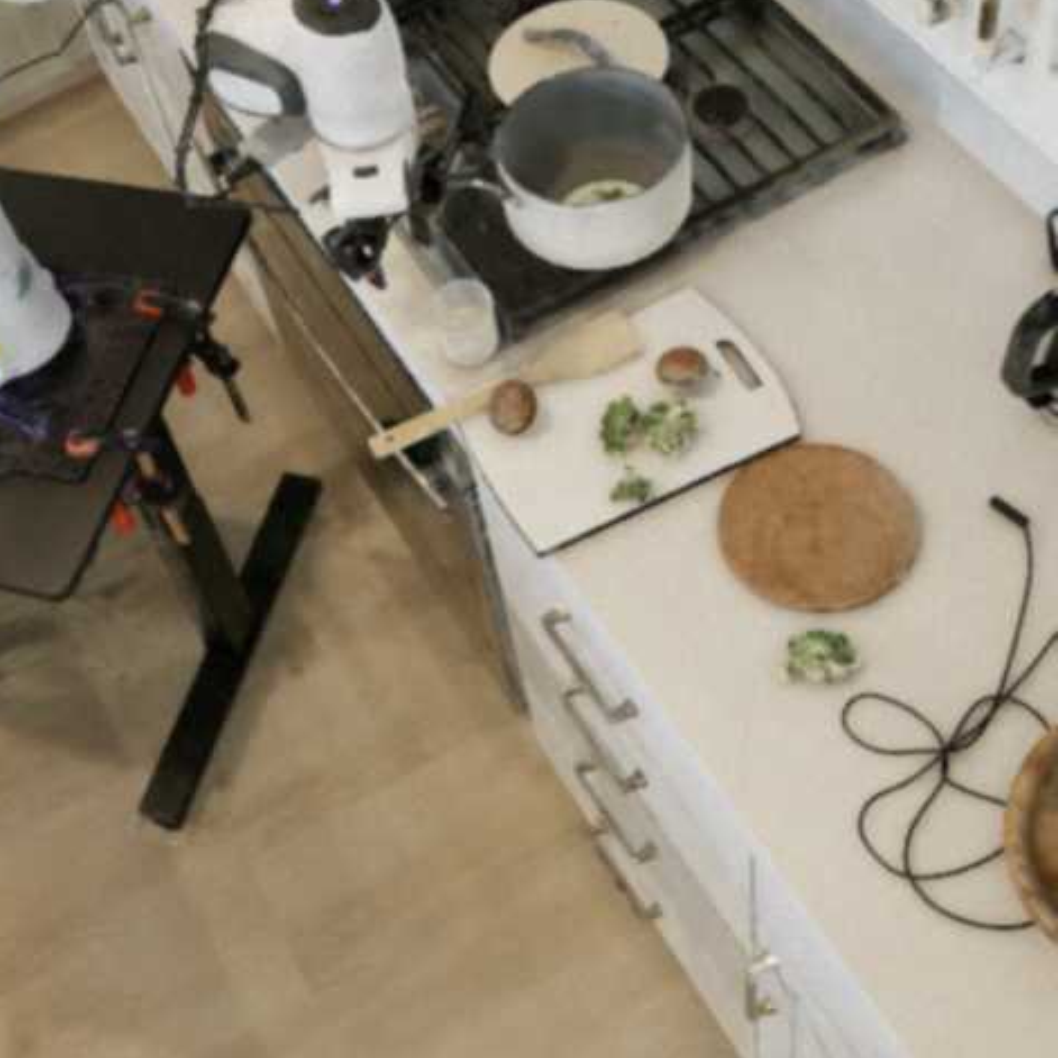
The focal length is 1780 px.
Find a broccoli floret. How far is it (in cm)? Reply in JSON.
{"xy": [814, 641], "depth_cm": 157.5}
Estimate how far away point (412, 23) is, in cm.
220.1
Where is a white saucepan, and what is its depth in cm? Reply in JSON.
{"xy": [562, 167], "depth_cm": 194.5}
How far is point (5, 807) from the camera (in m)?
2.740
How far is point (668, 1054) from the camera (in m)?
2.339
